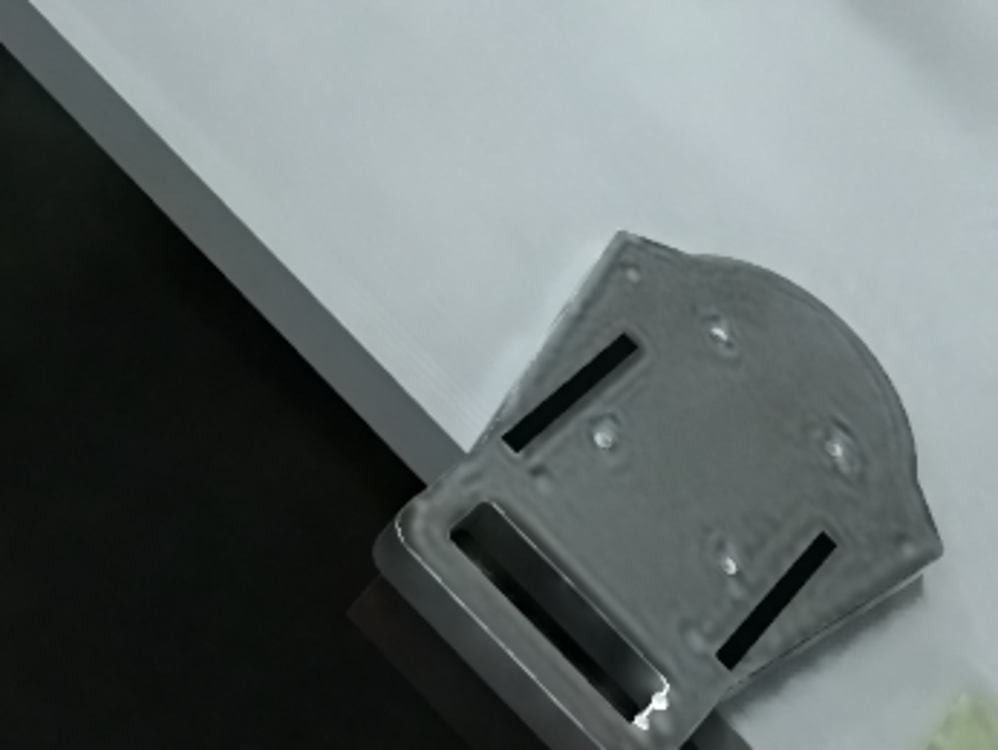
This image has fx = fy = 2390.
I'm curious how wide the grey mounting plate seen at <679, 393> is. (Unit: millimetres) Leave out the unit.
147
